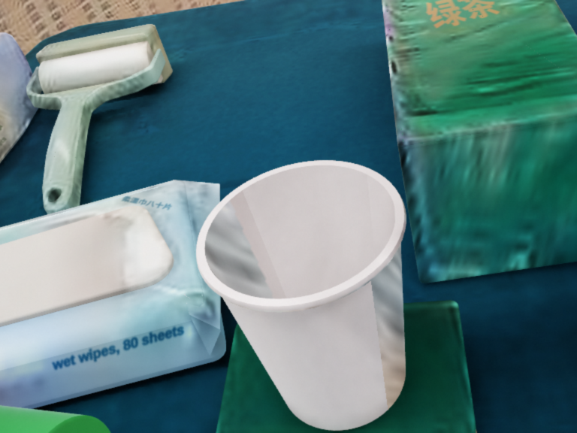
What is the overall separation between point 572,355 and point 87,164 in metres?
0.381

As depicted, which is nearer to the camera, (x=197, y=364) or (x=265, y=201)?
(x=265, y=201)

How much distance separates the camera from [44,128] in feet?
1.984

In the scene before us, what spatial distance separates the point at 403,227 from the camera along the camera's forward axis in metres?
0.228

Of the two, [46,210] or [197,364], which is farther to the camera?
[46,210]

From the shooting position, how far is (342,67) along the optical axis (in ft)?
1.860

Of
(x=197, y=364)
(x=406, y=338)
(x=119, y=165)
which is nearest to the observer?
(x=406, y=338)

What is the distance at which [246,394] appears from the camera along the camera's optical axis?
0.299m

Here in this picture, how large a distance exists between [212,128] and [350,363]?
0.332 metres

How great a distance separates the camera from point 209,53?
642 millimetres

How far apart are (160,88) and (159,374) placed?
0.321 metres

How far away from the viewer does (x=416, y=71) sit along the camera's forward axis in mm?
355

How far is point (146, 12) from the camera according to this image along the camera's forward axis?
40.25 inches

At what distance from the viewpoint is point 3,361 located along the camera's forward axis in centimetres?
34.0

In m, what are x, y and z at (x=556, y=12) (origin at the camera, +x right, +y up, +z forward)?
(0.144, 0.110, 0.367)

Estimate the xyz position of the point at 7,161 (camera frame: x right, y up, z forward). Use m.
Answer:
(-0.228, 0.044, 0.575)

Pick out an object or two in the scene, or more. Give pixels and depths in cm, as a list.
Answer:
- green box (509, 155): 31.2 cm
- light green lint roller (96, 86): 57.2 cm

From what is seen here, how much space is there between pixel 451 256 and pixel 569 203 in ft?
0.208
